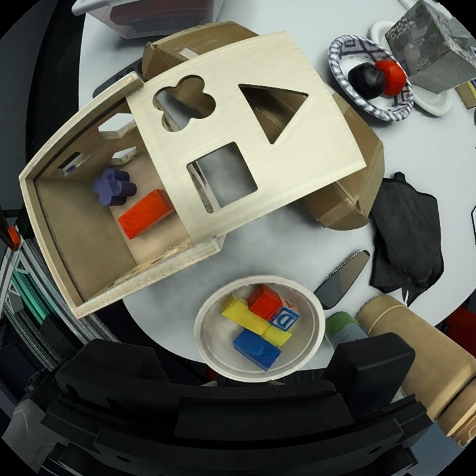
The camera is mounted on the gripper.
Operator: How far left/right must the TCP travel to sit in line with the wooden shape sorter cube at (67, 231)?
Robot: Should be 16.1 cm to the left.
Operator: How far are the pincers' tips from the letter block at (281, 318)?
Robot: Around 12.2 cm, I'd say.
Operator: how far is the metal cake server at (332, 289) in front of gripper along the direction its pointing
Robot: Around 14.9 cm forward.
